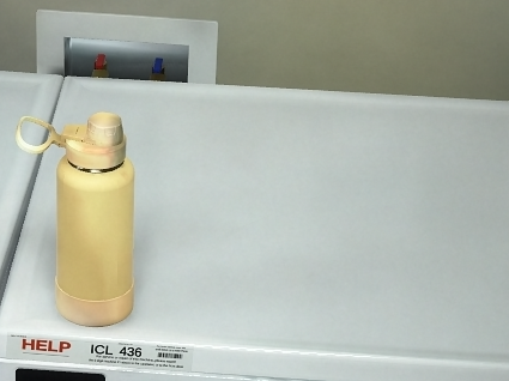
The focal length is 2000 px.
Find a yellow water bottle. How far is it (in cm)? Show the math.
Location: (79, 199)
Edge pixels: (56, 240), (134, 240)
Apparent span = 134 − 56 = 78 px
Physical span ≈ 9.1 cm
Distance from the camera = focal length × physical span / apparent span = 2000 × 9.1 / 78 = 233.3 cm
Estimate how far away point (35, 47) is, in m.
3.052
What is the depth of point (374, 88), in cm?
302.1
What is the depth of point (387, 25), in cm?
296.5
